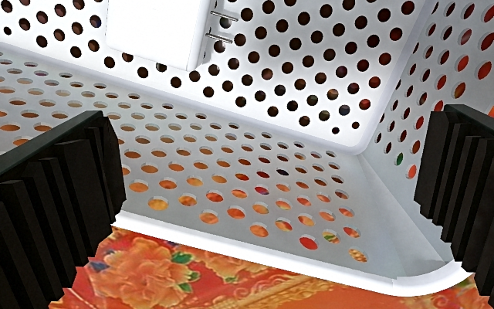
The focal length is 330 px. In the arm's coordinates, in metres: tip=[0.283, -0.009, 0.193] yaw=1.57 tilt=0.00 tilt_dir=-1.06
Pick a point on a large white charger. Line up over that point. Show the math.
Large white charger: pixel (162, 23)
Going straight down, the gripper lands at: (268, 61)
Error right in the image ~ -0.058 m
Error up in the image ~ 0.026 m
Image right, in the arm's axes = (cos(yaw), sin(yaw)) = (cos(1.57), sin(1.57)) = (0.001, 1.000)
Image up, in the arm's axes = (-sin(yaw), cos(yaw)) = (-1.000, 0.001)
Move = error right * image right + error up * image up = -0.058 * (0.001, 1.000) + 0.026 * (-1.000, 0.001) = (-0.026, -0.058) m
Target = tip + move = (0.283, -0.009) + (-0.026, -0.058) = (0.257, -0.067) m
Length of the move = sqrt((-0.026)**2 + (-0.058)**2) = 0.064 m
Lined up to begin with (within 0.02 m)? 0.064 >= 0.02, so no
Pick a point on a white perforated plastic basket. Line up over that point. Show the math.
White perforated plastic basket: pixel (384, 210)
Going straight down, the gripper lands at: (268, 61)
Error right in the image ~ 0.063 m
Error up in the image ~ -0.072 m
Image right, in the arm's axes = (cos(yaw), sin(yaw)) = (cos(1.57), sin(1.57)) = (0.001, 1.000)
Image up, in the arm's axes = (-sin(yaw), cos(yaw)) = (-1.000, 0.001)
Move = error right * image right + error up * image up = 0.063 * (0.001, 1.000) + (-0.072) * (-1.000, 0.001) = (0.072, 0.063) m
Target = tip + move = (0.283, -0.009) + (0.072, 0.063) = (0.355, 0.054) m
Length of the move = sqrt(0.072**2 + 0.063**2) = 0.096 m
Lined up to begin with (within 0.02 m)? 0.096 >= 0.02, so no
